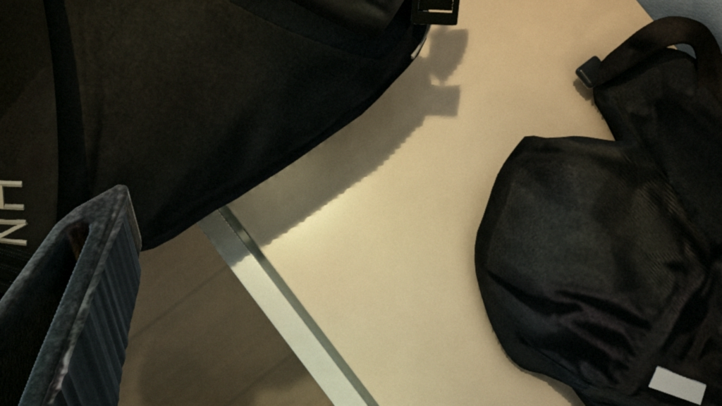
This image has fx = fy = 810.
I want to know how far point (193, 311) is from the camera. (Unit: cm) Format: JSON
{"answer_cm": 121.7}
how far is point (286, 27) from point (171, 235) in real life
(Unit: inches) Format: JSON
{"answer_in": 5.5}
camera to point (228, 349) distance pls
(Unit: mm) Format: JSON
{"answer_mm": 1212}
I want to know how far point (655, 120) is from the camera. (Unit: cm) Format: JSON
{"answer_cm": 57.5}
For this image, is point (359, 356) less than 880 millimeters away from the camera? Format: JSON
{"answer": true}
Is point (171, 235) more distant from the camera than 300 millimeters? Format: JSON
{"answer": true}
